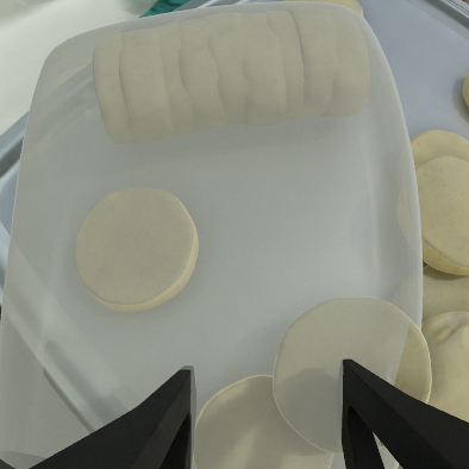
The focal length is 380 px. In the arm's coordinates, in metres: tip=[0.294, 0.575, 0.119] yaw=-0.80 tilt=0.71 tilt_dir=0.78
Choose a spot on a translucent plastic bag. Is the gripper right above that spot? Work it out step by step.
Translucent plastic bag: pixel (208, 129)
Spot straight below the gripper: (264, 380)
Gap right in the image ≈ -0.017 m
Gap up in the image ≈ 0.075 m
Image right, in the arm's axes = (cos(yaw), sin(yaw)) = (cos(-0.80), sin(-0.80)) = (0.697, -0.717)
Image up, in the arm's axes = (-sin(yaw), cos(yaw)) = (0.717, 0.697)
Move = gap right × image right + gap up × image up = -0.017 × (0.697, -0.717) + 0.075 × (0.717, 0.697) = (0.042, 0.064) m
New position = tip + move = (0.294, 0.575) + (0.042, 0.064) = (0.336, 0.639) m
Length of the move = √(0.042² + 0.064²) = 0.077 m
Lined up (within 0.02 m)? 0.077 ≥ 0.02, so no
